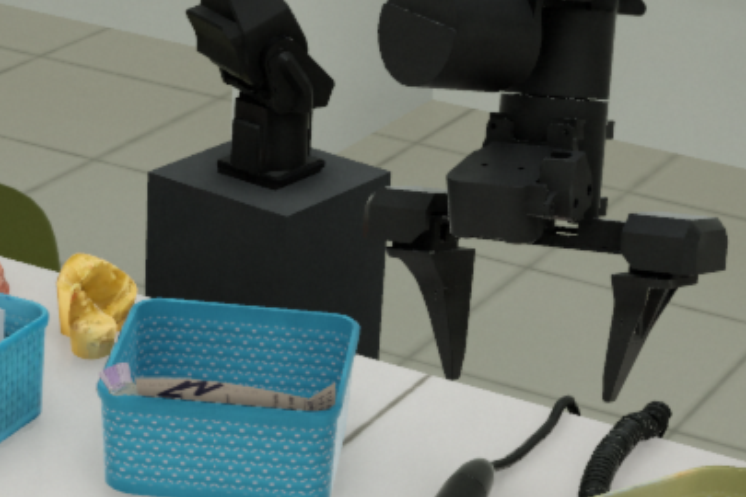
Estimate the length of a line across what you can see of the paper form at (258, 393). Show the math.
True span ≈ 11.4 cm
Endpoints: (136, 389), (335, 397)
Span in the image = sqrt((335 - 136)^2 + (397 - 389)^2) = 199 px
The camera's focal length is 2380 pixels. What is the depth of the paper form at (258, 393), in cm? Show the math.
Depth = focal length * true span / span in the image = 2380 * 11.4 / 199 = 136.3 cm
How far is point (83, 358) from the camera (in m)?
1.564
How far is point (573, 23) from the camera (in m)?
1.215
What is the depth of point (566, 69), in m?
1.217
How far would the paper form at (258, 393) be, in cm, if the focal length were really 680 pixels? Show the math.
Depth = focal length * true span / span in the image = 680 * 11.4 / 199 = 39.0 cm
